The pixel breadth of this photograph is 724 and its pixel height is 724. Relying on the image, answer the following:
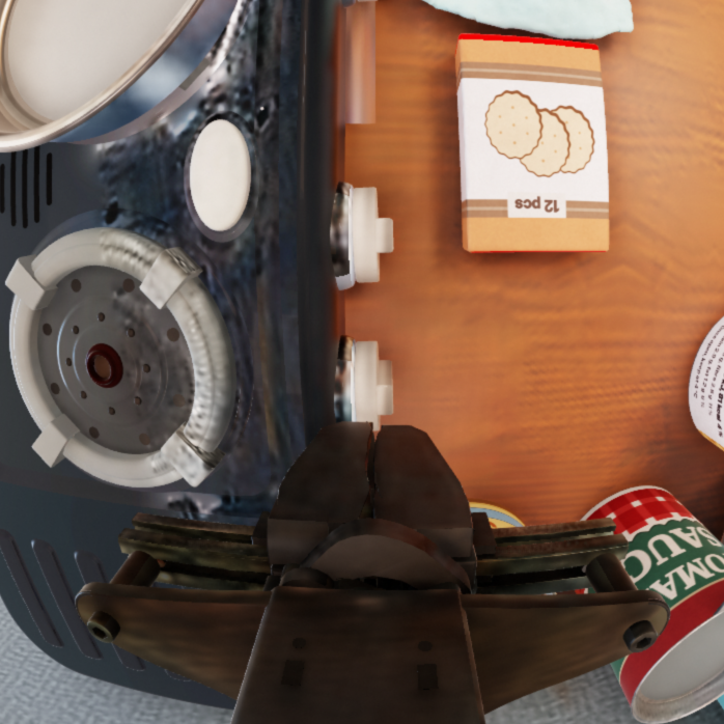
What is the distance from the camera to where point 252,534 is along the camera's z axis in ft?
0.29

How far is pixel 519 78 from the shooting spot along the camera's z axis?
0.408 feet

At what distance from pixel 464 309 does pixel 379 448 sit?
0.242 feet

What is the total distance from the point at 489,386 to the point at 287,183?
10.2 centimetres

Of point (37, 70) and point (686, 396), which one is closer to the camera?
point (37, 70)

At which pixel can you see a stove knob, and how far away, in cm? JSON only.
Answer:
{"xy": [364, 218], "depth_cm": 12.9}

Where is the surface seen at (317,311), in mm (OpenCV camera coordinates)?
(-12, -13, 127)

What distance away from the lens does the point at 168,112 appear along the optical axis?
0.11m

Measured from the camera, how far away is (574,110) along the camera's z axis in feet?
0.41

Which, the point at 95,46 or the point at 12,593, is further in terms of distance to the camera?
the point at 12,593

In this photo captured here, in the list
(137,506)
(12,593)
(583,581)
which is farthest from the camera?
(12,593)

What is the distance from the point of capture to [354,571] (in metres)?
0.07

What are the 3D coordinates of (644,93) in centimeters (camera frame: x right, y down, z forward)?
(10.6, -9.9, 13.8)

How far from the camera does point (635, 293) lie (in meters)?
0.16

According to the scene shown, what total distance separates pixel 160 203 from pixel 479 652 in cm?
12.9

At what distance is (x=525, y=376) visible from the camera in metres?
0.17

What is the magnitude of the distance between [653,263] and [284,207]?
136 mm

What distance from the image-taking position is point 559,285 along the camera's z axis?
0.527 feet
